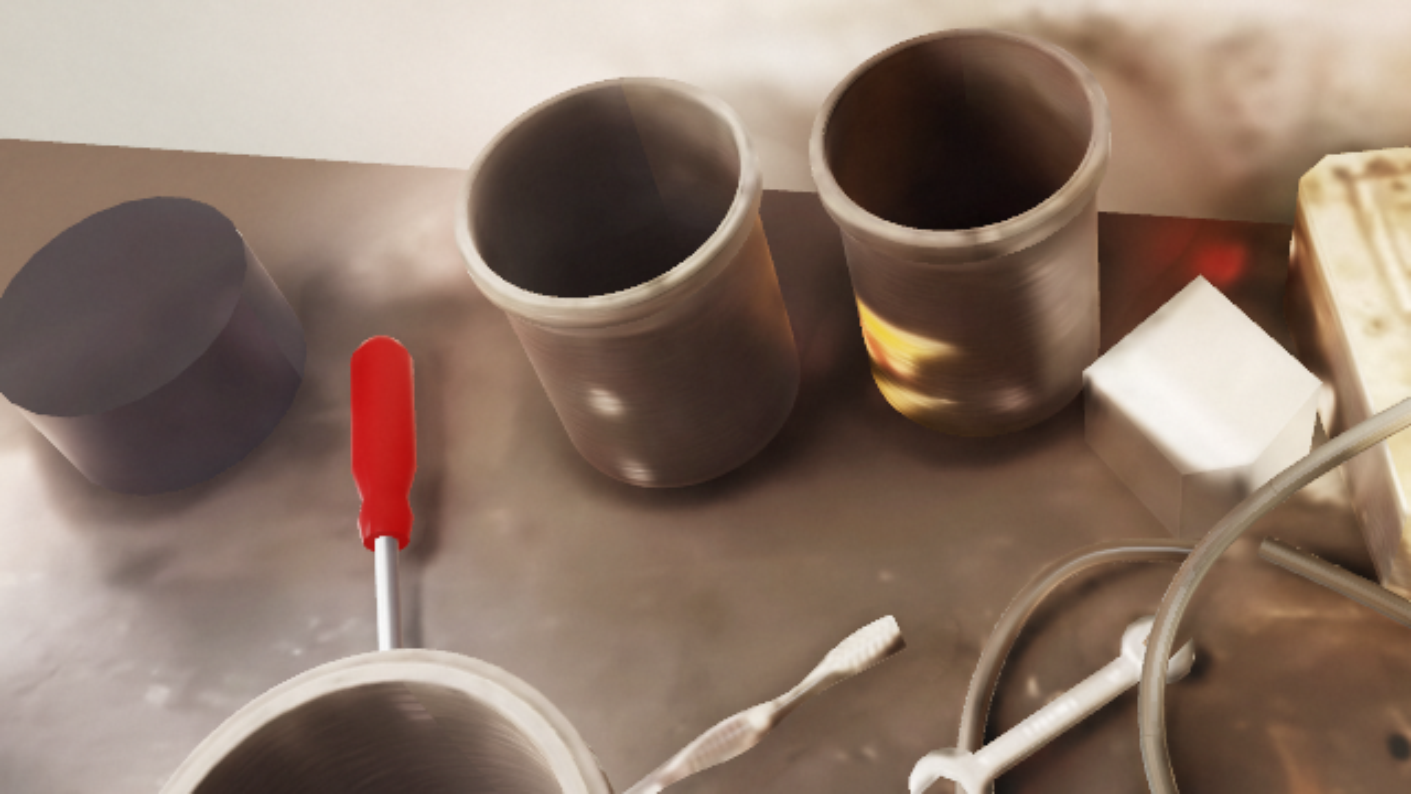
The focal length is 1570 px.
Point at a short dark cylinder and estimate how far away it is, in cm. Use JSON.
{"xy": [128, 298], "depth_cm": 65.0}
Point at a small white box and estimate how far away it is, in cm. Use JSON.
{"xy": [1215, 382], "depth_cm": 53.4}
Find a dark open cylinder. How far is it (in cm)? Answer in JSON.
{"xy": [977, 133], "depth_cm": 58.7}
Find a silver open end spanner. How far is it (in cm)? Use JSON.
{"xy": [971, 777], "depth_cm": 50.9}
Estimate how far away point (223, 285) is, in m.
0.643
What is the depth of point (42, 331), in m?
0.650
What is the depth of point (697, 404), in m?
0.572
